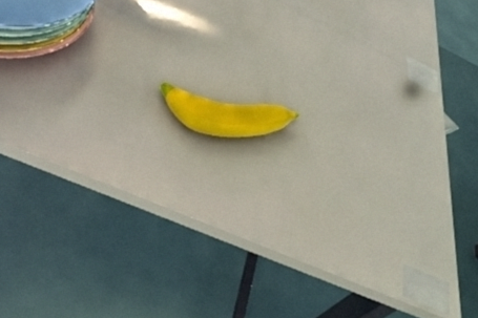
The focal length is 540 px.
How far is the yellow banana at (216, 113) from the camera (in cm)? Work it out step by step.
Actual span: about 13.0 cm
Opposite edges: (168, 104), (282, 127)
Apparent span = sqrt((282 - 168)^2 + (127 - 104)^2) = 116 px
Depth = focal length * actual span / apparent span = 540 * 13.0 / 116 = 60.5 cm
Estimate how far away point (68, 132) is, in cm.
51.2
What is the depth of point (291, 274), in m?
1.458
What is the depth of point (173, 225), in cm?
138.5
